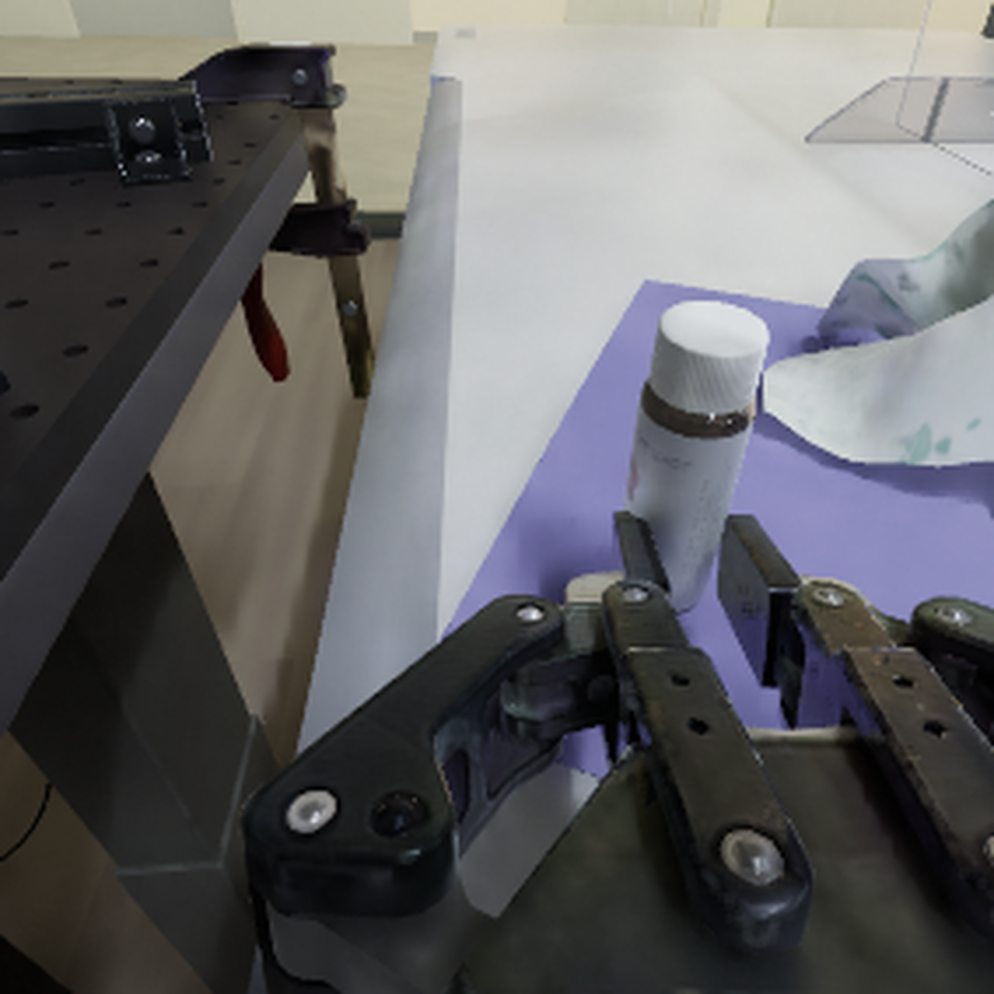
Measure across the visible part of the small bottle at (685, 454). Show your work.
Real size ~ 2.2 cm
Edges: (633, 442), (739, 468)
Apparent size = sqrt((739 - 633)**2 + (468 - 442)**2) = 109 px
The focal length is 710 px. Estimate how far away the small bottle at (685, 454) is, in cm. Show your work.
Distance from the camera = focal length * real size / apparent size = 710 * 2.2 / 109 = 14.3 cm
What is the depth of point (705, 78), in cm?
74.9
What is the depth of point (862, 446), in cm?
24.1
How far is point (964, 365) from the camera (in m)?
0.220
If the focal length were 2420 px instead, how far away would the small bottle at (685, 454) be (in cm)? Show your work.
Distance from the camera = focal length * real size / apparent size = 2420 * 2.2 / 109 = 48.8 cm
